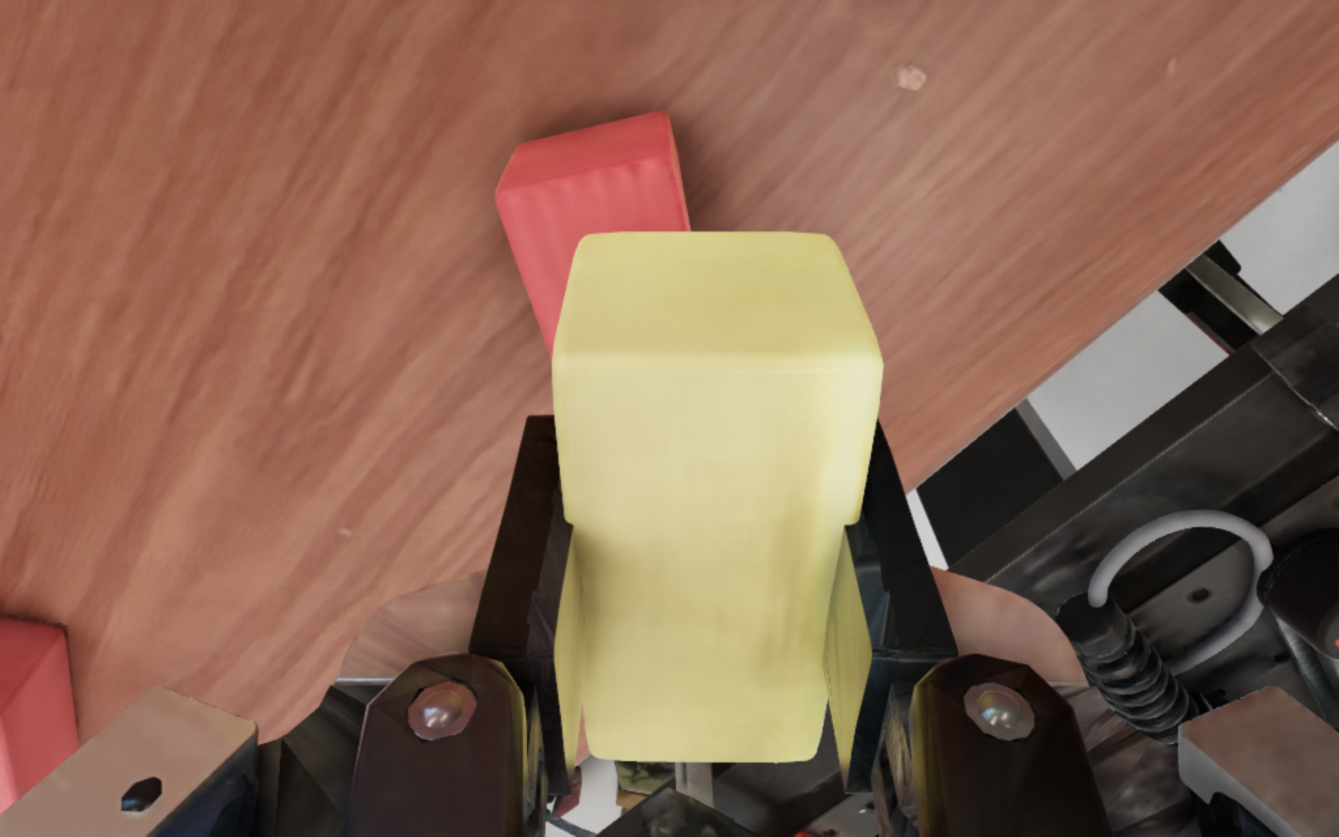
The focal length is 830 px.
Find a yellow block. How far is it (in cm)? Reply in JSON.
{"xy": [738, 538], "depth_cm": 8.3}
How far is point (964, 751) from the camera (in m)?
0.06
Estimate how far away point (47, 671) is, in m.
0.23
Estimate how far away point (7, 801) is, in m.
0.23
